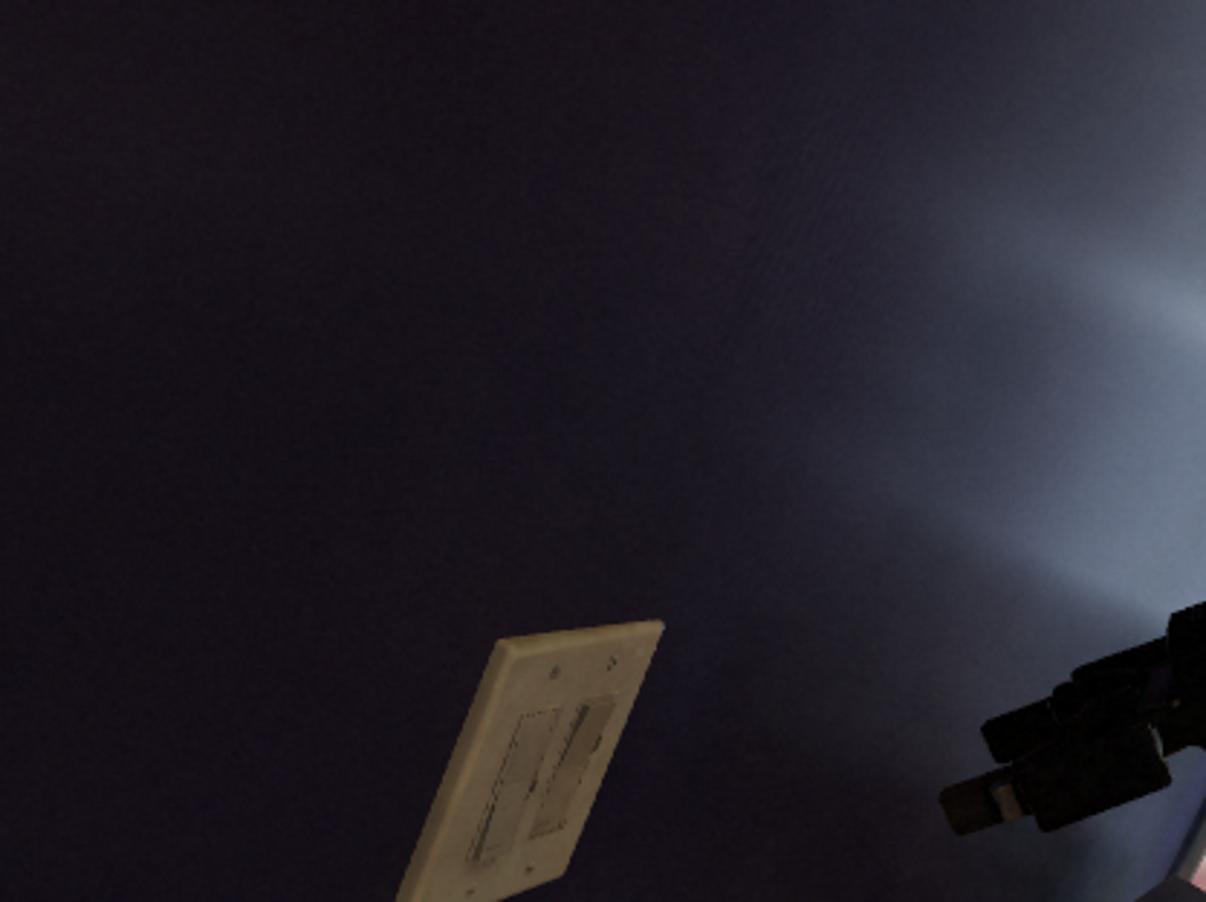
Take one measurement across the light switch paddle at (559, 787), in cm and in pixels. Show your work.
Real size ≈ 6.4 cm
Opposite edges: (537, 835), (601, 699)
Size in pixels = √((601 − 537)² + (835 − 699)²) = 150 px
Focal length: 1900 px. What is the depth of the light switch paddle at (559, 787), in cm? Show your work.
Depth = focal length × real size / size in pixels = 1900 × 6.4 / 150 = 81.1 cm
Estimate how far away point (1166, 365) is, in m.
1.351
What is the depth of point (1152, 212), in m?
1.148
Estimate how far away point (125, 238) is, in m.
0.445
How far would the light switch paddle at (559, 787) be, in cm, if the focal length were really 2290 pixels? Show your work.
Depth = focal length × real size / size in pixels = 2290 × 6.4 / 150 = 97.7 cm
